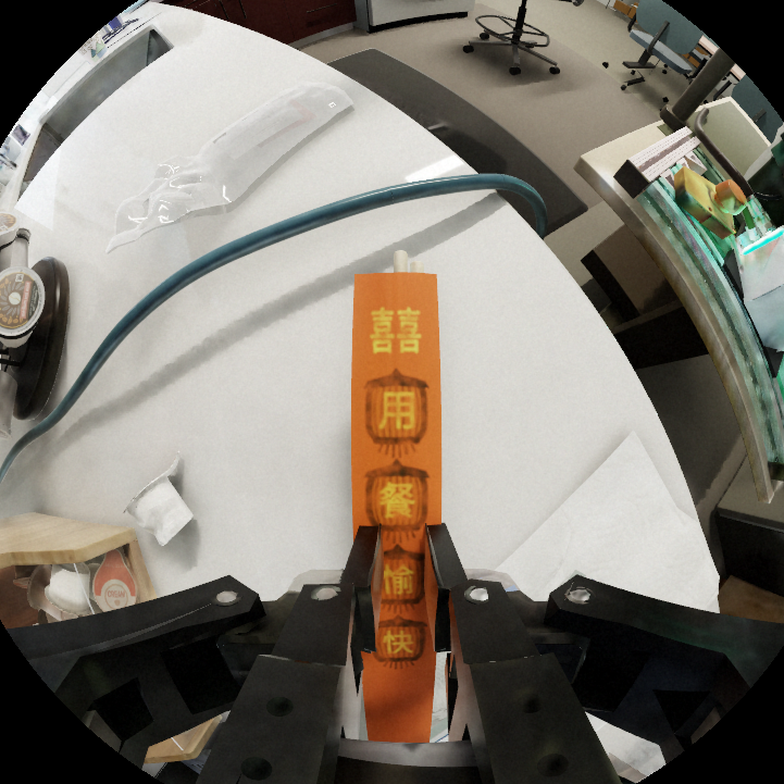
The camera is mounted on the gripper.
**Question:** Which way, and how far, should the hand shift sideways to be centered on the cable near 281,227? I need it in inches.
**Answer:** Left: 2.0 in

**Question:** Say whether the creamer cup near 156,517 is left of the gripper.
**Answer:** Yes

**Question:** Checking alignment with the clear packet near 239,158: does the arm go left or right?
**Answer:** Left

**Question:** what is distance of the cable near 281,227 to the camera
I need it in inches.
**Answer:** 4.7 in

**Question:** How far must the end effector move forward until its tips are level with the clear packet near 239,158? I need it in inches.
**Answer:** 1.8 in

